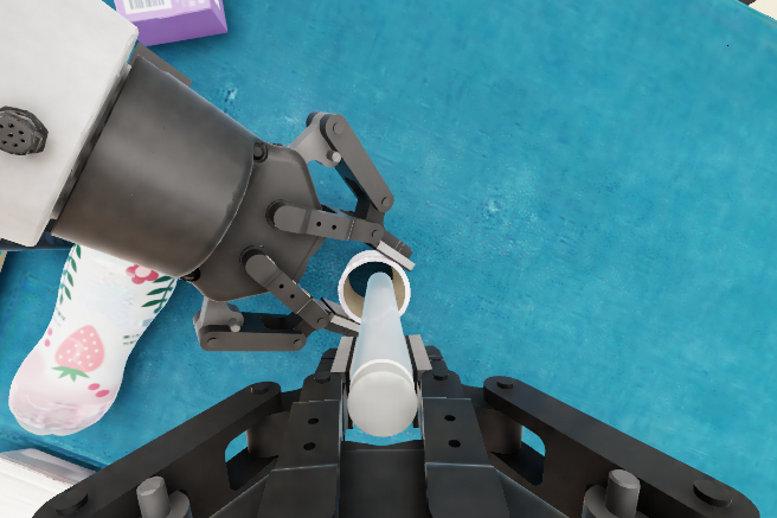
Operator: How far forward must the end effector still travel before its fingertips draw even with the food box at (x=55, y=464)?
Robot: approx. 5.2 in
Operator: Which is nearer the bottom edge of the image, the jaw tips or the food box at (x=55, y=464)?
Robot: the food box at (x=55, y=464)
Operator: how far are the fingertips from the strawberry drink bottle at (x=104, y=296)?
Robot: approx. 8.5 in
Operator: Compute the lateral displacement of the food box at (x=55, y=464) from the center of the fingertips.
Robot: left 11.7 in
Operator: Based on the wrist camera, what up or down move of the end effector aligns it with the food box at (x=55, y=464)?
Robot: down 6.5 in
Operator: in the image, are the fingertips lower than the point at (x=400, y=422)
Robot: no
